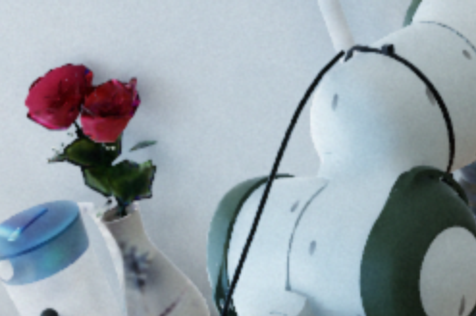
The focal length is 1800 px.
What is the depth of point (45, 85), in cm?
217.1
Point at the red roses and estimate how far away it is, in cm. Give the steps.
Position in the image: (101, 149)
Edges: (74, 65), (105, 208)
Apparent size = √((105 − 74)² + (208 − 65)²) = 146 px
True size ≈ 17.7 cm
Depth = focal length × true size ÷ apparent size = 1800 × 17.7 ÷ 146 = 218.2 cm
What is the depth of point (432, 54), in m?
1.260
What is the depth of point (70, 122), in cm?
219.8
